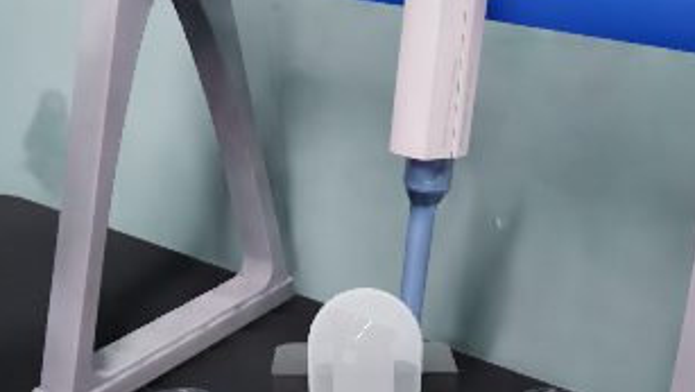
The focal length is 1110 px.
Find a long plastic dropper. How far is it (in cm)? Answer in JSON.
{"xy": [358, 352], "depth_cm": 13.5}
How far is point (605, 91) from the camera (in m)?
0.487
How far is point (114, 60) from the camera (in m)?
0.481
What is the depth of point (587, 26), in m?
0.364
